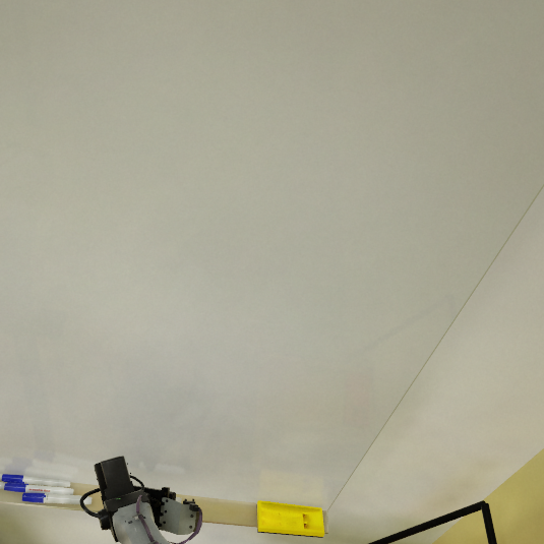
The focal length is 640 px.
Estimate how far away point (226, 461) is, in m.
1.260
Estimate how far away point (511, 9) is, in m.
0.543
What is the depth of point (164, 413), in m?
1.122
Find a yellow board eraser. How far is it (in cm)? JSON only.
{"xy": [277, 520], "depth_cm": 137.1}
